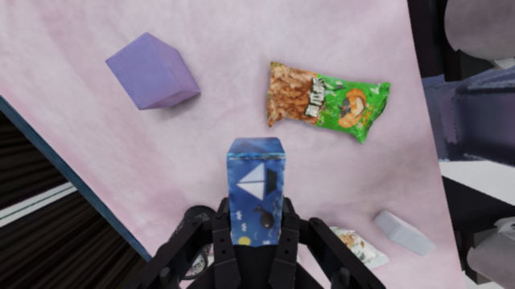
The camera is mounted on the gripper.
gripper aperture needed for the purple cube? Tell me briefly.
roughly 10.0 cm
